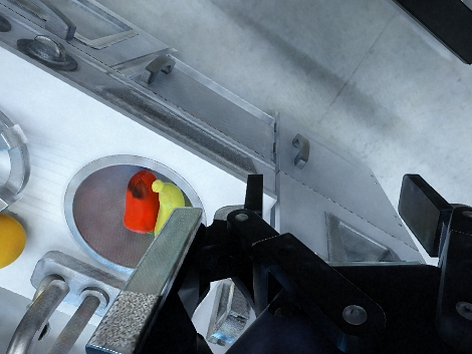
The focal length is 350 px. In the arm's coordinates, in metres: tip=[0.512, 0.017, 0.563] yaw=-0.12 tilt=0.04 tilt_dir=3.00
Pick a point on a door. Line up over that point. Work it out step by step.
Door: pixel (216, 109)
Going straight down, the gripper lands at: (290, 53)
Error right in the picture ≈ -0.122 m
Error up in the picture ≈ -0.059 m
Picture right, in the arm's axes = (cos(yaw), sin(yaw)) = (cos(-0.12), sin(-0.12)) = (0.993, -0.120)
Picture up, in the arm's axes = (-sin(yaw), cos(yaw)) = (0.120, 0.993)
Move = error right × picture right + error up × picture up = -0.122 × (0.993, -0.120) + (-0.059) × (0.120, 0.993) = (-0.128, -0.044) m
Goal = tip + move = (0.512, 0.017) + (-0.128, -0.044) = (0.384, -0.027) m
Distance to move = √((-0.128)² + (-0.044)²) = 0.135 m
Lined up already (within 0.02 m)? 0.135 ≥ 0.02, so no
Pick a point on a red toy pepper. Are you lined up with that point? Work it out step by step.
Red toy pepper: pixel (141, 207)
Going straight down, the gripper lands at: (290, 53)
Error right in the picture ≈ -0.189 m
Error up in the picture ≈ -0.133 m
Picture right, in the arm's axes = (cos(yaw), sin(yaw)) = (cos(-0.12), sin(-0.12)) = (0.993, -0.120)
Picture up, in the arm's axes = (-sin(yaw), cos(yaw)) = (0.120, 0.993)
Move = error right × picture right + error up × picture up = -0.189 × (0.993, -0.120) + (-0.133) × (0.120, 0.993) = (-0.204, -0.109) m
Goal = tip + move = (0.512, 0.017) + (-0.204, -0.109) = (0.308, -0.092) m
Distance to move = √((-0.204)² + (-0.109)²) = 0.231 m
Lined up (within 0.02 m)? 0.231 ≥ 0.02, so no
